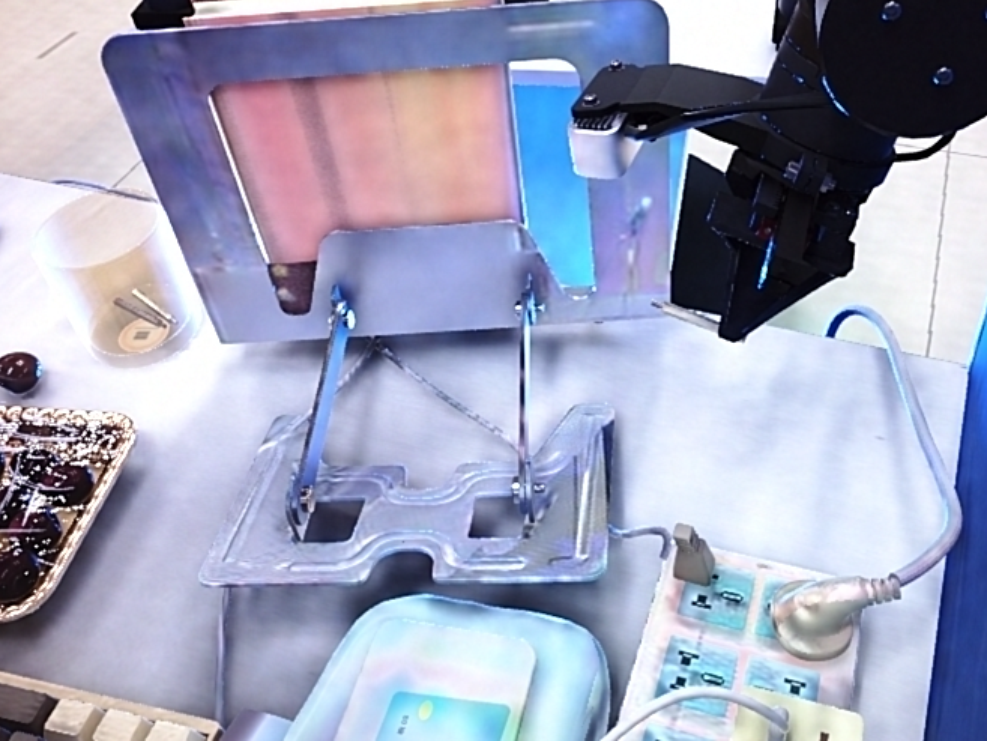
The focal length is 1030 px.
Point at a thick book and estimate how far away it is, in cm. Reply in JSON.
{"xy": [374, 175], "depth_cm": 55.4}
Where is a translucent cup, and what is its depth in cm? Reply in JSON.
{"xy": [129, 286], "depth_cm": 61.5}
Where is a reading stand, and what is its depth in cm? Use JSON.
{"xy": [570, 472], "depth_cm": 53.9}
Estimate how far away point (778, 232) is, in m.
0.375
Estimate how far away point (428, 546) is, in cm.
48.5
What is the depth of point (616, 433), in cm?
59.3
